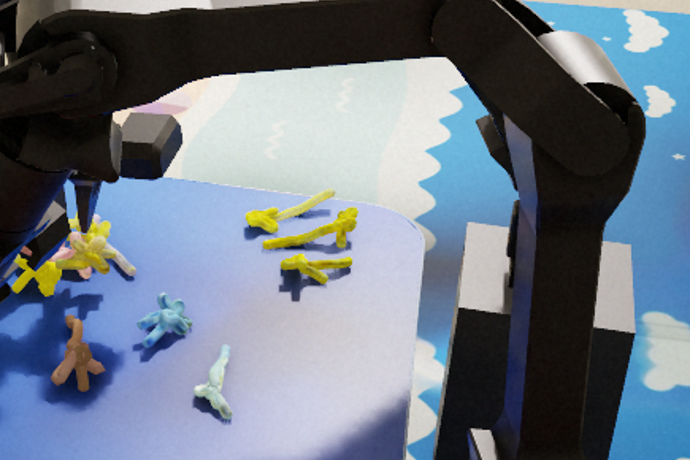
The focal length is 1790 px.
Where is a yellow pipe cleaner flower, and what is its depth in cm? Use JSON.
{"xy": [48, 270], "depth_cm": 141.3}
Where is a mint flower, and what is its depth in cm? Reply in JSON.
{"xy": [199, 391], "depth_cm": 130.2}
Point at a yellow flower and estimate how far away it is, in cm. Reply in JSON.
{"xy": [349, 219], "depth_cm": 150.8}
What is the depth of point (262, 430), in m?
1.279
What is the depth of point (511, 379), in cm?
99.4
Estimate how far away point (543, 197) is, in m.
0.887
